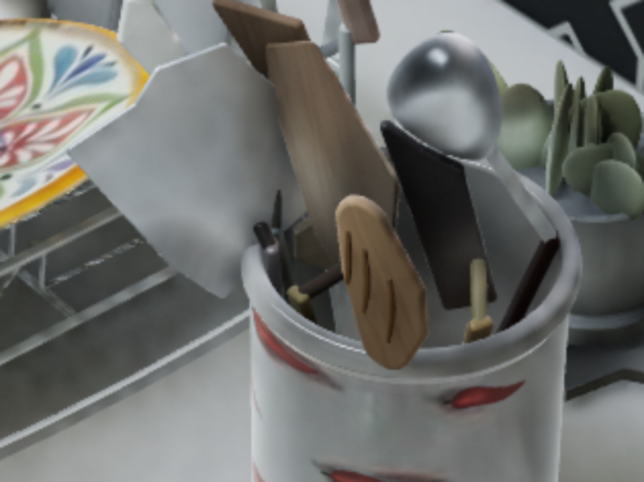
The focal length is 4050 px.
Give the depth of the wooden slotted spoon @ [387, 272] relative to the camera.
A) 7.51 m B) 3.47 m C) 16.26 m D) 1.60 m
D)
From this vantage point, how far off is pixel [166, 301]?
A) 1.96 m B) 4.05 m
A)
Along the viewing direction, how far away is the spatula @ [219, 143]?
A) 1.68 m B) 3.96 m C) 2.58 m
A)
What depth does the camera see the shiny metal utensil @ [428, 88] at?
A) 2.32 m B) 1.64 m
B)
Okay, how far behind the wooden turner @ [332, 119] does pixel [97, 76] sit?
A) 0.06 m B) 0.26 m C) 0.03 m D) 0.13 m
B)
